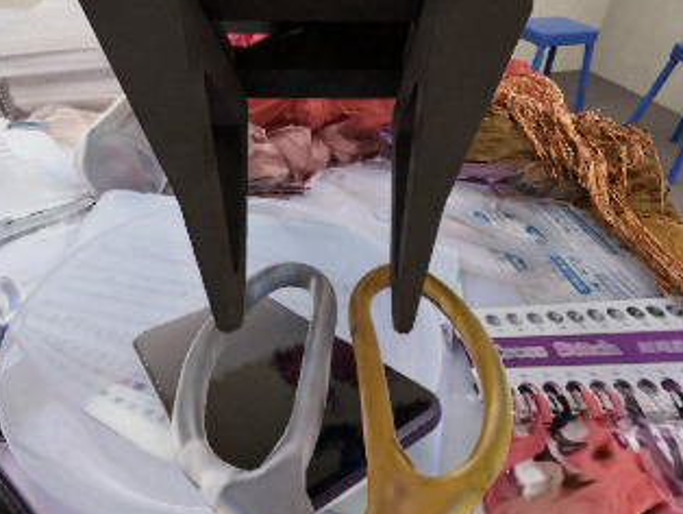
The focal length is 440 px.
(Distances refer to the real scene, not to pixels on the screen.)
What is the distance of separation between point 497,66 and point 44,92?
1.860 feet

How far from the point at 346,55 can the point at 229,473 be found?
119mm

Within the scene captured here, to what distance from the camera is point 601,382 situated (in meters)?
0.233

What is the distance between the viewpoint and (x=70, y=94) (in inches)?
20.25

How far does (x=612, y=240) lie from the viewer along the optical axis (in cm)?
35.3

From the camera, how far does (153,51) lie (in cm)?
8.9

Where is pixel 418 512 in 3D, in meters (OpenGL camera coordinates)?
(0.018, -0.060, -0.095)

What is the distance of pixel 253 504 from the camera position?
0.097 metres

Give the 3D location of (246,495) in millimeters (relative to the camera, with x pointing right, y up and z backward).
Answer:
(-22, -57, -98)

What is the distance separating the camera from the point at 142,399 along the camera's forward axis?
0.225 metres

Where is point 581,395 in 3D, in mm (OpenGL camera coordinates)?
(125, -74, -220)

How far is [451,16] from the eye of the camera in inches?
3.53

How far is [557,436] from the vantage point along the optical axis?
0.207 metres

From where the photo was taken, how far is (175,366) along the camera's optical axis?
205 mm

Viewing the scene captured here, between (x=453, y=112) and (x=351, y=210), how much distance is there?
29.6 centimetres

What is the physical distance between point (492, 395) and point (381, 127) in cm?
36.2
